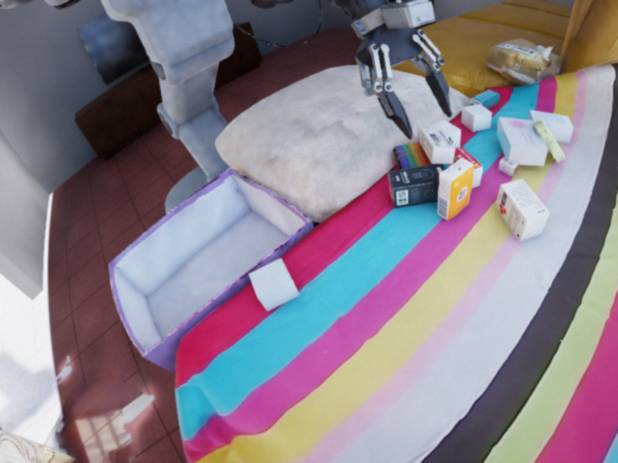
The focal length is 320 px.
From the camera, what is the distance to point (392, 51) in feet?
1.015

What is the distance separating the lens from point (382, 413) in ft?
0.875

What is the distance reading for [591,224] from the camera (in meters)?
0.325

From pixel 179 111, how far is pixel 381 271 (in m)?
0.840

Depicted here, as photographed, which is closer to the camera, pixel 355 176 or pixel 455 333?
pixel 455 333

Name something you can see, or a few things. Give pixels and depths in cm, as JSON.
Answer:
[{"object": "small white box", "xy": [472, 114], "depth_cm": 49.2}, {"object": "black box", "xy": [413, 185], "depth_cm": 40.5}, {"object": "orange white box", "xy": [463, 179], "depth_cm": 35.8}, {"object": "plain white box", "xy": [270, 291], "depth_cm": 35.4}, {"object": "large white box", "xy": [528, 150], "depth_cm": 39.1}]

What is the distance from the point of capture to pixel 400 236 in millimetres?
402

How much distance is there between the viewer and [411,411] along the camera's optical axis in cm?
26.0

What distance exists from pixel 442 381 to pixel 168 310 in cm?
48.6

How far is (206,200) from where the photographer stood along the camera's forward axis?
59.9cm

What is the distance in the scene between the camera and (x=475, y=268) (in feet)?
1.122

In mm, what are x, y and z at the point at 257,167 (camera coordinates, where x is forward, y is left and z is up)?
(548, 90, 113)

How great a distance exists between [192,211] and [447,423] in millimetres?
545

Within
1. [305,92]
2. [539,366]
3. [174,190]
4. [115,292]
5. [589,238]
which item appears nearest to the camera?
[539,366]

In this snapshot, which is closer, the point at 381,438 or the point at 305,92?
the point at 381,438

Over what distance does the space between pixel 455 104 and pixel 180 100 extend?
73.4 cm

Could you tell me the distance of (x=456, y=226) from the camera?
0.390 metres

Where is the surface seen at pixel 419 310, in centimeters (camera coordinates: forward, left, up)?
(32.8, -12.2, -8.7)
